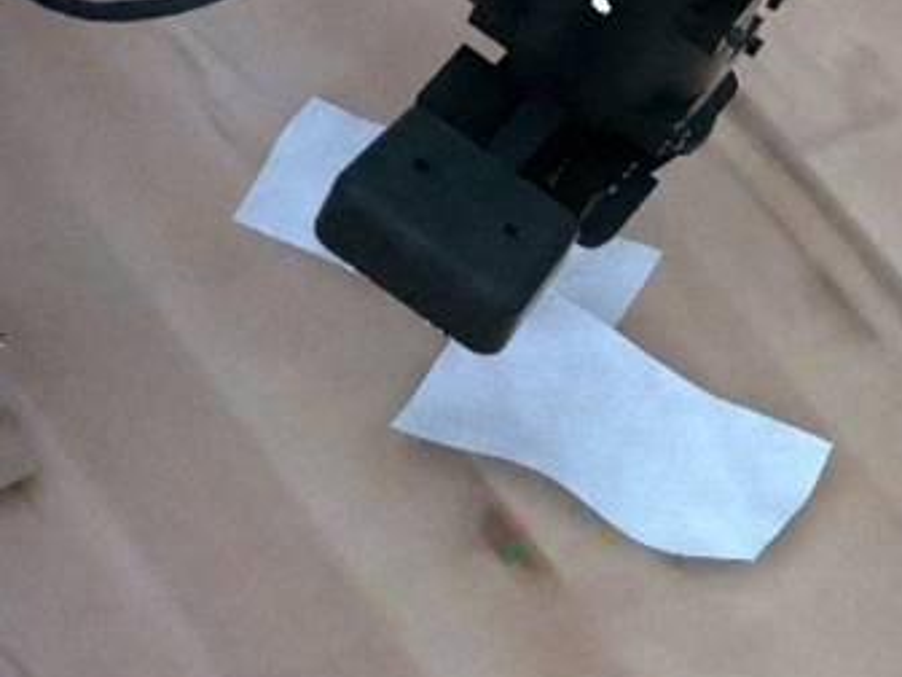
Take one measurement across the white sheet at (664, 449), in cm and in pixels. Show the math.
Actual span ~ 10.2 cm
Endpoints: (445, 348), (797, 511)
Apparent span = sqrt((797 - 445)**2 + (511 - 348)**2) = 388 px
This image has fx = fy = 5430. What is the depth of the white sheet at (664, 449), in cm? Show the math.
Depth = focal length * actual span / apparent span = 5430 * 10.2 / 388 = 142.7 cm
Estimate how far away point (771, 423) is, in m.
1.378
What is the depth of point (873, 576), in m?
1.354
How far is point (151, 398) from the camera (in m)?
1.371
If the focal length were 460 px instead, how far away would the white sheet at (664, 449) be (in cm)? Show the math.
Depth = focal length * actual span / apparent span = 460 * 10.2 / 388 = 12.1 cm
